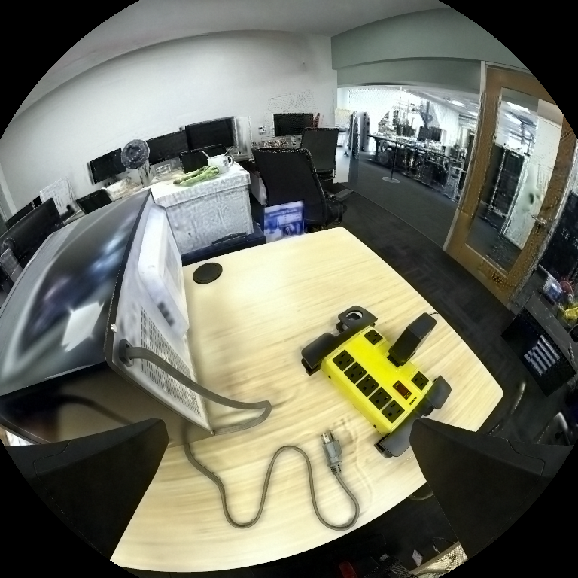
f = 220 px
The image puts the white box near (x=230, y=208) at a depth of 29.3 in.
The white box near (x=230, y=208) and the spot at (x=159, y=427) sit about 30.7 in from each other.
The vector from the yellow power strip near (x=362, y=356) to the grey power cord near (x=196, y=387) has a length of 10.0 in.
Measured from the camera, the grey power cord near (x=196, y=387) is 7.4 in away.
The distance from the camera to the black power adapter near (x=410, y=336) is 11.2 in.
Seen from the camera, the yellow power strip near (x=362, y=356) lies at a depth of 13.3 in.
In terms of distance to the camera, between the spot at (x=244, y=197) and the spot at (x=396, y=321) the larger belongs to the spot at (x=244, y=197).
